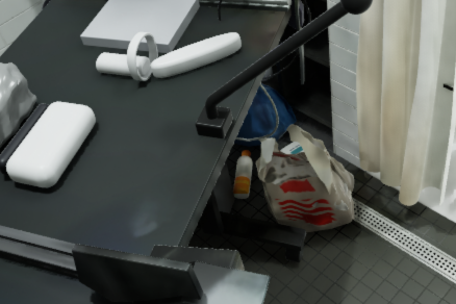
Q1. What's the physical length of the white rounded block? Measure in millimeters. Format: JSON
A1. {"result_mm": 169}

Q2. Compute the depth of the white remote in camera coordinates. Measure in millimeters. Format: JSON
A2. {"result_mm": 1123}

